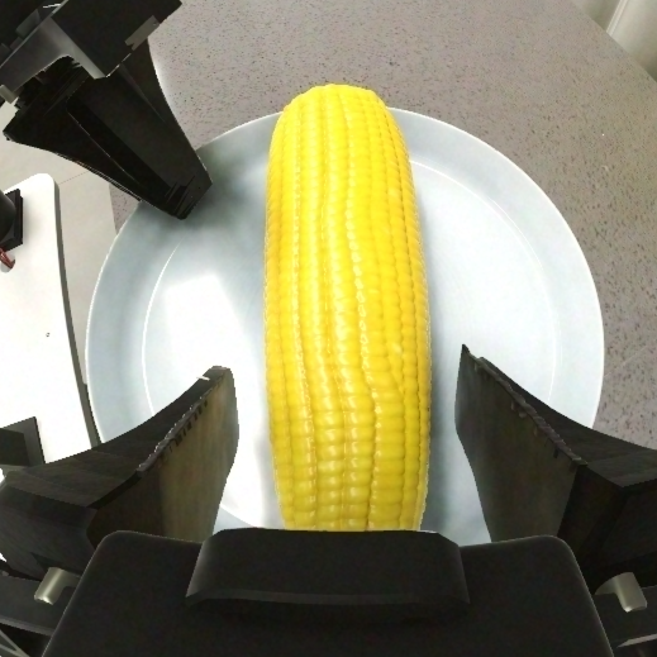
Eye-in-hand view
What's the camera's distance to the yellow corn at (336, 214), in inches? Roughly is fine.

4 inches

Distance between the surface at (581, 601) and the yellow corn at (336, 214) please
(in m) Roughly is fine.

0.10 metres

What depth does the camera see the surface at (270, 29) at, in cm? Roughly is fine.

38 centimetres

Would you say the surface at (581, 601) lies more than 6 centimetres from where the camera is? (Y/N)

N

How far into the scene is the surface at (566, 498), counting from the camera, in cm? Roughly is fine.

6 centimetres

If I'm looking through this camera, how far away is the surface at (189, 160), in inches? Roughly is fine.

6 inches

